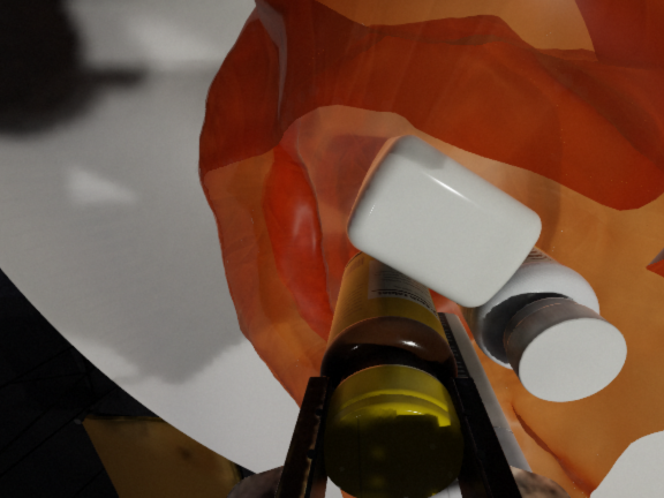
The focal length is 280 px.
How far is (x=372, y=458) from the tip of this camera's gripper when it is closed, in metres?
0.02

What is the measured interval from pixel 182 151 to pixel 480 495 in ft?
0.69

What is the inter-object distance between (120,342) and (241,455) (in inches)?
5.95

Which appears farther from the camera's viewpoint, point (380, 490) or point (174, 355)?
point (174, 355)

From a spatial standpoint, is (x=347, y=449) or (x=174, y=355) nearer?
(x=347, y=449)

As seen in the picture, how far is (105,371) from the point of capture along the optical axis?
26.8cm

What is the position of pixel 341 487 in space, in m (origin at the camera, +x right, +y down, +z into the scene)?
(0.005, 0.068, 0.081)

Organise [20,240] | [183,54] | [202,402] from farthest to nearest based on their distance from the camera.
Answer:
[202,402] → [20,240] → [183,54]

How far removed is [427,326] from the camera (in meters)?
0.09

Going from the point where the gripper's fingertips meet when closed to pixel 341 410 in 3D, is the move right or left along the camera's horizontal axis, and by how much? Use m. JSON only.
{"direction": "left", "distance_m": 0.017}

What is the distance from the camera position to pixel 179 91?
17.7cm

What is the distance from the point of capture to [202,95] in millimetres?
175

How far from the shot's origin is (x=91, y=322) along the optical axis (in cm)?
25.0

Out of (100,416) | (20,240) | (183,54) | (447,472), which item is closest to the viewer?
(447,472)

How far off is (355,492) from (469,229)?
0.274 ft

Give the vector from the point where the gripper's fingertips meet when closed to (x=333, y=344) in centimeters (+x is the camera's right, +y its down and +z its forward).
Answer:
(-1.8, -1.7, 0.5)

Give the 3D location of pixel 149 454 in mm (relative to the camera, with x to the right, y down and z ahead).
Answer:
(-490, 582, 893)

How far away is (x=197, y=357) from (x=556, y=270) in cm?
25.7

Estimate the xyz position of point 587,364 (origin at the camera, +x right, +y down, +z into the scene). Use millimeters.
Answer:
(96, 43, 90)

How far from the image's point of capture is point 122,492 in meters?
0.96

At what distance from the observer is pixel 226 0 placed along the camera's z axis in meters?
0.16

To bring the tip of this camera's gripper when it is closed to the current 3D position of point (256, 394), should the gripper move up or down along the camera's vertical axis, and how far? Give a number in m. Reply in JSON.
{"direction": "down", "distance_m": 0.075}

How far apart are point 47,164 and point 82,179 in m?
0.02

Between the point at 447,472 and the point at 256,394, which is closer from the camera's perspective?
the point at 447,472

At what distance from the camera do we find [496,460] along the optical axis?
6.0 cm

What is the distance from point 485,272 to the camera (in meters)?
0.08

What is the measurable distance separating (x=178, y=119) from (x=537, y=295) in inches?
8.34
